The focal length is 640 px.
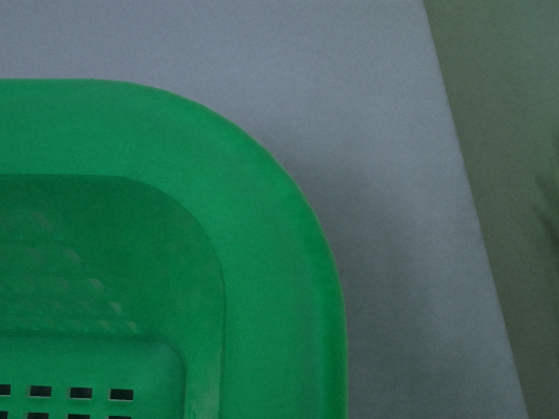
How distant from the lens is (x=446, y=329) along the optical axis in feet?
0.648

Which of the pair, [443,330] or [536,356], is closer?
[443,330]

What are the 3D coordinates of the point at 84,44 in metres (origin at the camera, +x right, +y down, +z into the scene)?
(-0.066, -0.056, 0.216)

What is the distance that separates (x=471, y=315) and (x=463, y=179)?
43 mm

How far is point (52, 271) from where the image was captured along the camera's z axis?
0.433 feet

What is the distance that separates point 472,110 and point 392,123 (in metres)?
0.065

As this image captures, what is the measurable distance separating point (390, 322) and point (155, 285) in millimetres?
89

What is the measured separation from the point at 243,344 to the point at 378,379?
11.7cm

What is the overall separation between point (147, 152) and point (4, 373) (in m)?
0.119

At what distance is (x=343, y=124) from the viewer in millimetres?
211

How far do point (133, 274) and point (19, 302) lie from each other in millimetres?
40

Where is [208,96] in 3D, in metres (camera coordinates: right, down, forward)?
(-0.024, -0.037, 0.213)

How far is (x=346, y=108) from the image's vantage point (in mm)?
212

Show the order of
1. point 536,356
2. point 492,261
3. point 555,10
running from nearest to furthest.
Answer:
point 555,10
point 536,356
point 492,261

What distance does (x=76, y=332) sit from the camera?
178 millimetres

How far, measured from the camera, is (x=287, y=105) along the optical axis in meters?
0.212

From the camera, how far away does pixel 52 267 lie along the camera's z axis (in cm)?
13.1

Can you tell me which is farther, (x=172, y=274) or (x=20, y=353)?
(x=20, y=353)

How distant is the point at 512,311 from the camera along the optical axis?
0.841ft

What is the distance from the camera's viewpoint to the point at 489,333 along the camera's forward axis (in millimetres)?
197

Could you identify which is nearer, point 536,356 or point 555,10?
point 555,10

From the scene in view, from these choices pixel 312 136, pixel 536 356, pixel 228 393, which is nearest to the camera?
pixel 228 393

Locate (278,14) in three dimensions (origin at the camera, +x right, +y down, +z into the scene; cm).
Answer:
(0.0, -6.7, 21.9)
